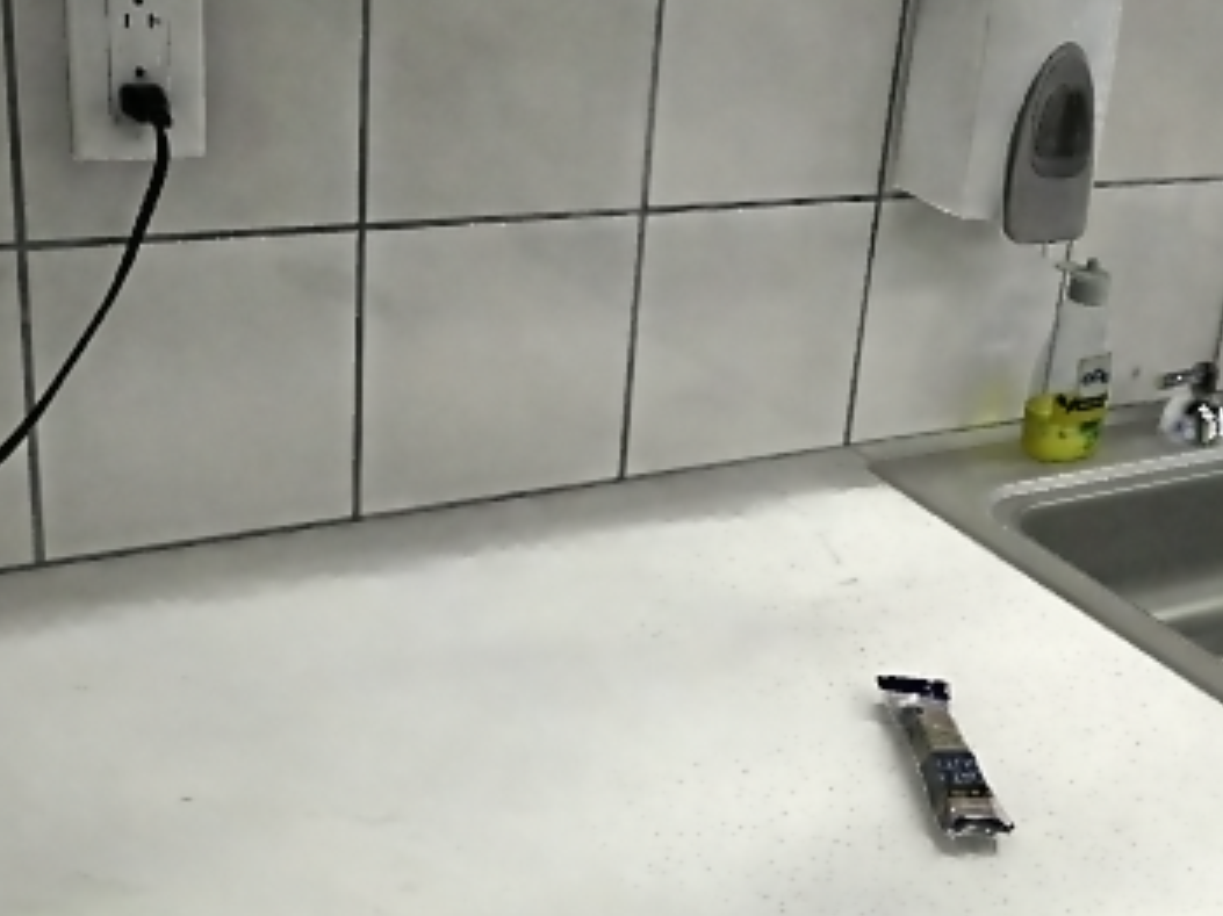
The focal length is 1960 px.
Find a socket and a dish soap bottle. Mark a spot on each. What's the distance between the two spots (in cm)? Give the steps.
Socket: pixel (158, 36), depth ~ 109.7 cm
Dish soap bottle: pixel (1064, 374), depth ~ 152.5 cm
Gap across the image ~ 56.8 cm
Depth gap = 152.5 - 109.7 = 42.8 cm
Total distance = sqrt(gap across the image**2 + depth gap**2) = sqrt(56.8**2 + 42.8**2) = 71.1 cm
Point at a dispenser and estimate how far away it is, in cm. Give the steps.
Pixel: (1057, 151)
Opposite edges: (1047, 59), (1047, 257)
Size in pixels = 257 - 59 = 198 px
Real size ~ 14.1 cm
Distance = focal length * real size / size in pixels = 1960 * 14.1 / 198 = 139.6 cm
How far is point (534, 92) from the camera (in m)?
1.255
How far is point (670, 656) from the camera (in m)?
1.200
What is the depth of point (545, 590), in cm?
125.8
